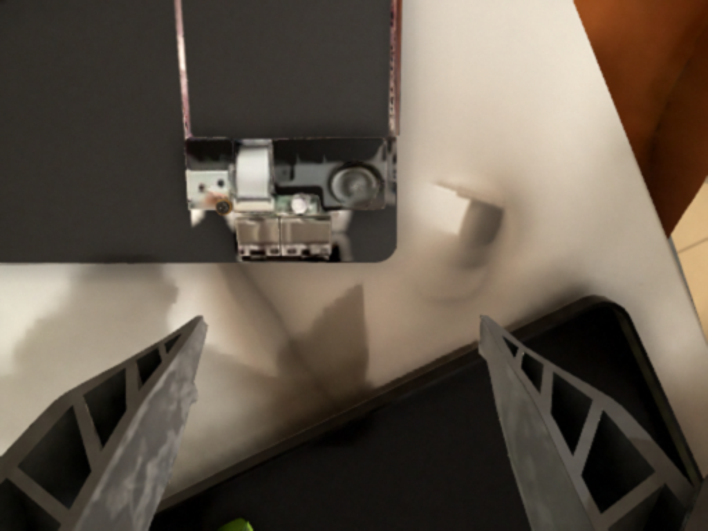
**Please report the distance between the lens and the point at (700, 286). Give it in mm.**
The point at (700, 286) sits 1007 mm from the camera.

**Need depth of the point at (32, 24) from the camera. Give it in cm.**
The estimated depth of the point at (32, 24) from the camera is 18.6 cm.

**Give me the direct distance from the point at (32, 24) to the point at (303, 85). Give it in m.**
The point at (32, 24) and the point at (303, 85) are 0.094 m apart.

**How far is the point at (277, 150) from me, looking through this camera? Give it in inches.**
From the lens, the point at (277, 150) is about 7.5 in away.

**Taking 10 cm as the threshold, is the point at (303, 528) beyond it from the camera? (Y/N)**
Y

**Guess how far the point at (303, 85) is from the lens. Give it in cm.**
Seen from the camera, the point at (303, 85) lies at a depth of 18.9 cm.

